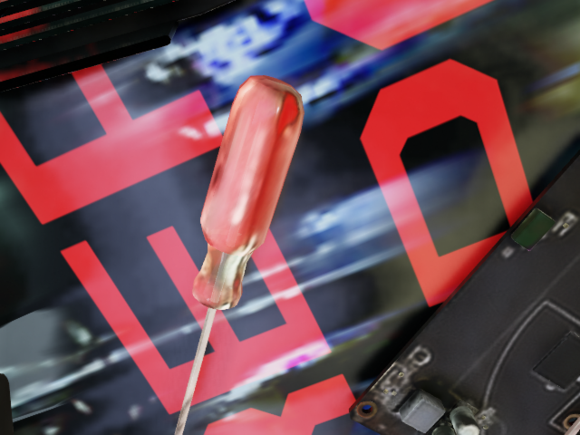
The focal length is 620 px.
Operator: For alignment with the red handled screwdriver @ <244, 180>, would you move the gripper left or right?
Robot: Left.
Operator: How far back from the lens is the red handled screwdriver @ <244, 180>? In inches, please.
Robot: 5.2 inches.
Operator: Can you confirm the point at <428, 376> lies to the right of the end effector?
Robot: Yep.
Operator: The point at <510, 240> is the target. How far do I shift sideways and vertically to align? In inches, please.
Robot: Right: 1.7 inches, then up: 0.2 inches.
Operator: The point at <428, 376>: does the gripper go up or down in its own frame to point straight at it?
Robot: Down.
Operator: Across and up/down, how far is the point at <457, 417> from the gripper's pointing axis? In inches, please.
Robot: Right: 1.4 inches, then down: 1.8 inches.
